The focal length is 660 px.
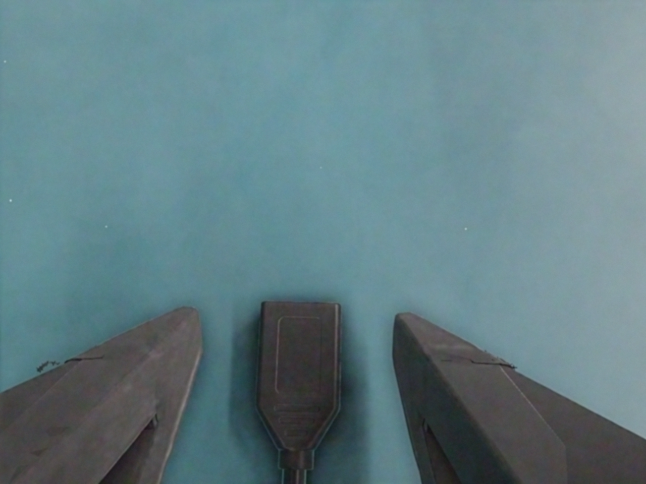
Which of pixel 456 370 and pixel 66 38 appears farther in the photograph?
pixel 66 38

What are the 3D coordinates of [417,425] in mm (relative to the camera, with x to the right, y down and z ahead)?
(16, 31, 110)

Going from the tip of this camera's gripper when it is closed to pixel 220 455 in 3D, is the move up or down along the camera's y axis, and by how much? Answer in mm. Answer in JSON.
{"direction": "down", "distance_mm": 26}

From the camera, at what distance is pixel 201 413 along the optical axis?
139 millimetres

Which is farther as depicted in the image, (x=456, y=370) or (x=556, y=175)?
(x=556, y=175)

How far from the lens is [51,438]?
74 mm

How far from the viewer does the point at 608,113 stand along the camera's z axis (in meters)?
0.161

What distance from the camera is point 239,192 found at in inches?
6.06

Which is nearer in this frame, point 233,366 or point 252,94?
point 233,366

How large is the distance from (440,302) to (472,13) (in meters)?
0.077

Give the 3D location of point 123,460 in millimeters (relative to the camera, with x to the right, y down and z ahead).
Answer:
(-31, 34, 103)

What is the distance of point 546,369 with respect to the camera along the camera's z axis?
142 millimetres

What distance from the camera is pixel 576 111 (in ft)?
0.529

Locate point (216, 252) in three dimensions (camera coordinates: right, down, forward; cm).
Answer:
(-2.4, 0.2, 14.9)

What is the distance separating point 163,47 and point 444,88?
71mm

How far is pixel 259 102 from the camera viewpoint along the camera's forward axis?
0.529 ft

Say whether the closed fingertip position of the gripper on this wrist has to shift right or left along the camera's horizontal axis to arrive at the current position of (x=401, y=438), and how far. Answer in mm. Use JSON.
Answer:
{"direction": "right", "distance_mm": 20}

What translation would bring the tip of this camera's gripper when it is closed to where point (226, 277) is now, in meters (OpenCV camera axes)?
(-0.018, -0.010, 0.022)

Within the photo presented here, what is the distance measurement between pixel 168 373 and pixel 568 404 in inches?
2.48

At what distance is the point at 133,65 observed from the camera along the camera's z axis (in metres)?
0.164

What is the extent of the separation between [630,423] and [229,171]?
10.5 centimetres

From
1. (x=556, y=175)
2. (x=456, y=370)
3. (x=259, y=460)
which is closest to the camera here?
(x=456, y=370)

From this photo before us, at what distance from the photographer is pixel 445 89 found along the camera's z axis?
163mm

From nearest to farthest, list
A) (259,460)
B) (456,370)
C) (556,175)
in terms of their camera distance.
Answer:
(456,370), (259,460), (556,175)

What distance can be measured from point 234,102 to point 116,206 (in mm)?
38

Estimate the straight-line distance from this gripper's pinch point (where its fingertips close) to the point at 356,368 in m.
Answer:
0.022

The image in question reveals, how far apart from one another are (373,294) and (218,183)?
0.147ft
